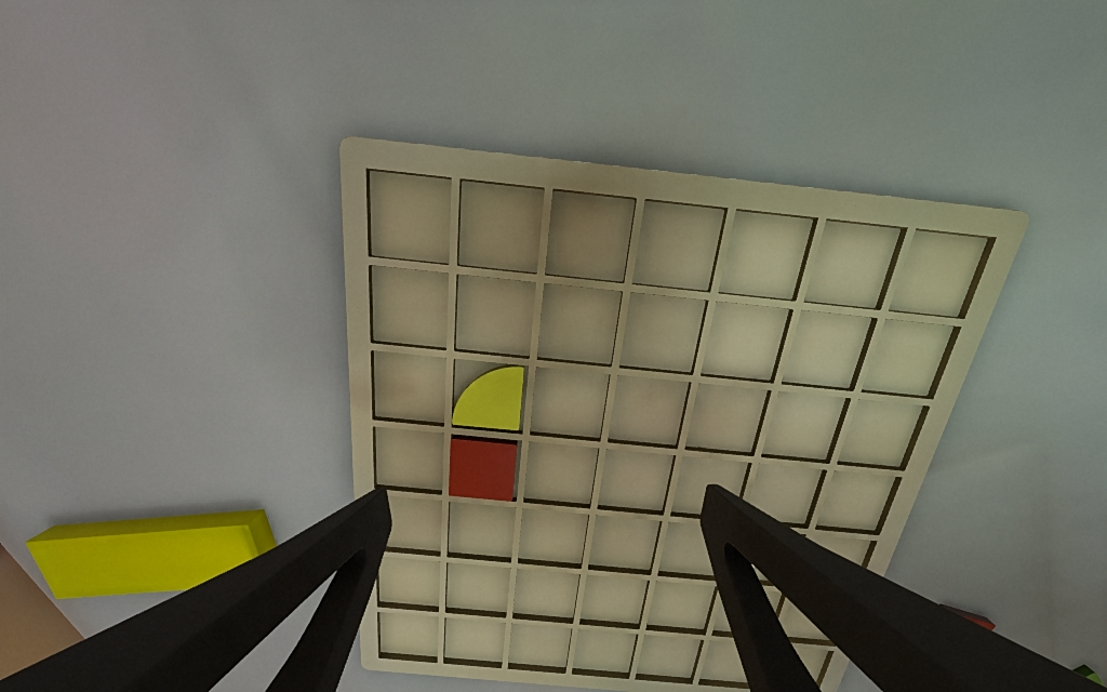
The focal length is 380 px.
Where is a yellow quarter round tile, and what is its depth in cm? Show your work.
Location: (482, 401)
Edge pixels: (462, 392), (521, 398)
Apparent size = √((521 − 462)² + (398 − 392)²) = 59 px
Real size ≈ 2.1 cm
Depth = focal length × real size / apparent size = 380 × 2.1 / 59 = 13.5 cm
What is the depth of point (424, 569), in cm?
16.2
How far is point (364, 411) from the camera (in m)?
0.140
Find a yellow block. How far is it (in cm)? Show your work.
Location: (61, 551)
Edge pixels: (148, 518), (154, 592)
Apparent size = √((154 − 148)² + (592 − 518)²) = 74 px
Real size ≈ 3.1 cm
Depth = focal length × real size / apparent size = 380 × 3.1 / 74 = 15.9 cm
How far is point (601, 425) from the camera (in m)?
0.144
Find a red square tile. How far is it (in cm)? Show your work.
Location: (485, 471)
Edge pixels: (449, 464), (515, 470)
Apparent size = √((515 − 449)² + (470 − 464)²) = 66 px
Real size ≈ 2.5 cm
Depth = focal length × real size / apparent size = 380 × 2.5 / 66 = 14.4 cm
